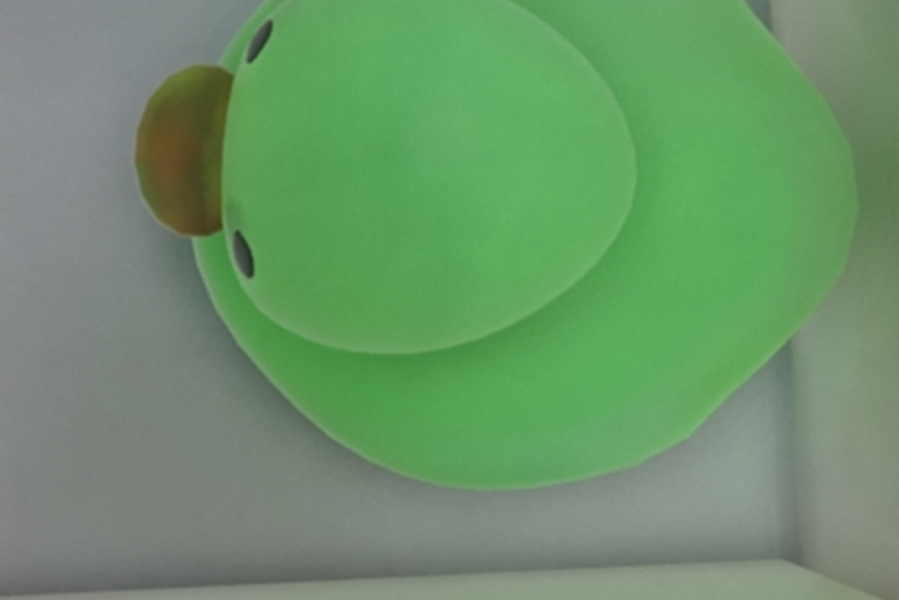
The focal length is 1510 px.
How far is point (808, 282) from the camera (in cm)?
11.4
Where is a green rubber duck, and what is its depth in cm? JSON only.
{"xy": [599, 215], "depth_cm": 9.3}
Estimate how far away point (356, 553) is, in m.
0.136
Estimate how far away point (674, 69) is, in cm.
11.4
